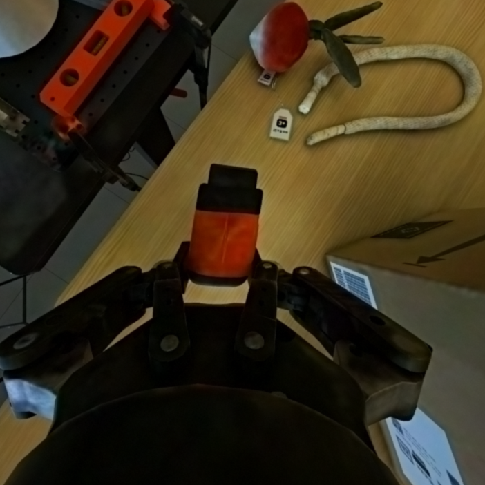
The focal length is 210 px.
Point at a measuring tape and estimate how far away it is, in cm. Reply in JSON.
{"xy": [223, 256], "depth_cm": 12.2}
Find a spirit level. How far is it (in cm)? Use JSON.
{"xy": [83, 59], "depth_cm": 26.2}
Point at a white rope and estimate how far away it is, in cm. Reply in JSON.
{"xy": [363, 57], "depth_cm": 33.5}
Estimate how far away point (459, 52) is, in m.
0.34
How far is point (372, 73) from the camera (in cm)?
35.0
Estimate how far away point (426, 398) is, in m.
0.20
